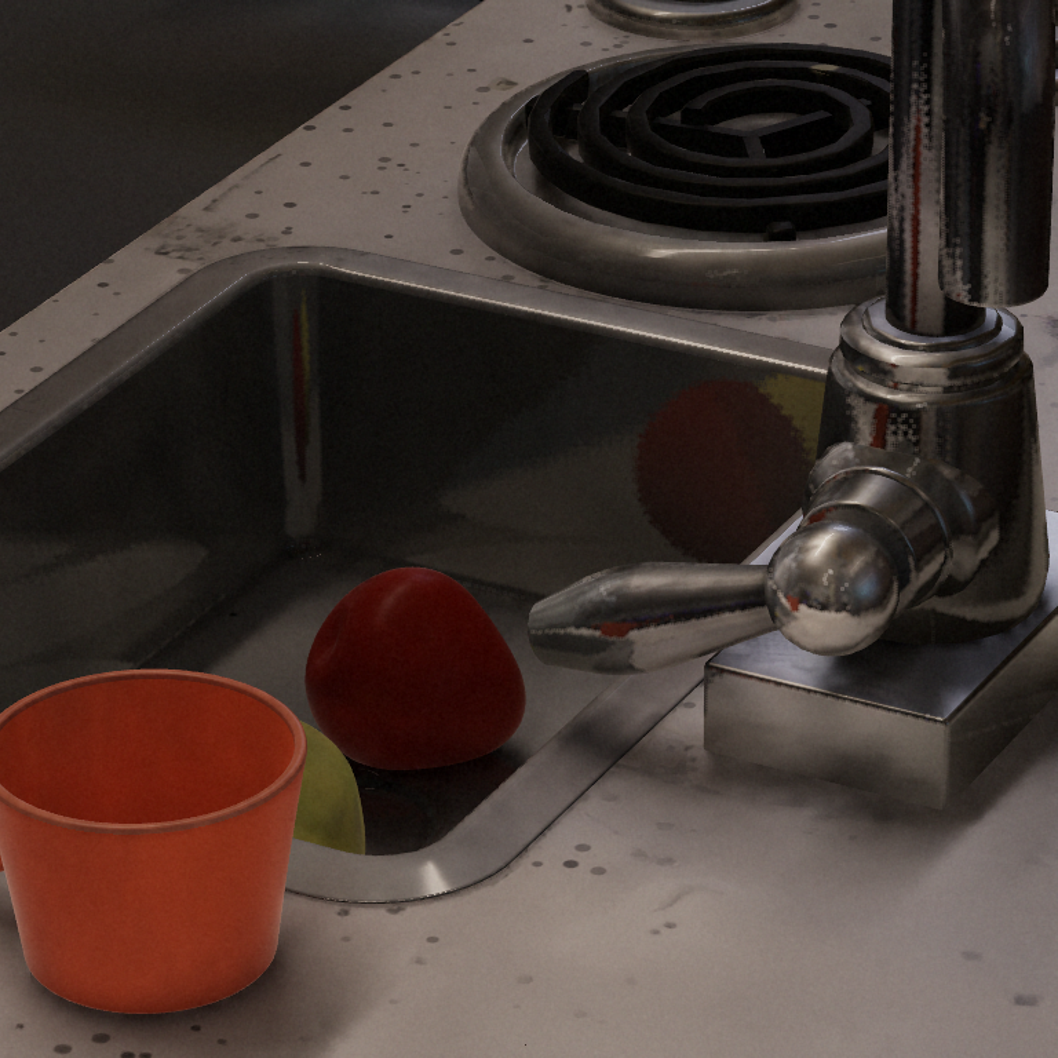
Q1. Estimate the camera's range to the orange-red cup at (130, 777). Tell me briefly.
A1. The camera is separated from the orange-red cup at (130, 777) by 991 millimetres.

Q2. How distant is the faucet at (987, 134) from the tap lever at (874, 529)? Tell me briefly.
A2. The straight-line distance between the tap lever at (874, 529) and the faucet at (987, 134) is 116 millimetres.

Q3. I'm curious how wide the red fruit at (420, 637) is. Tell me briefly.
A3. Side to side, the width of the red fruit at (420, 637) is about 43 millimetres.

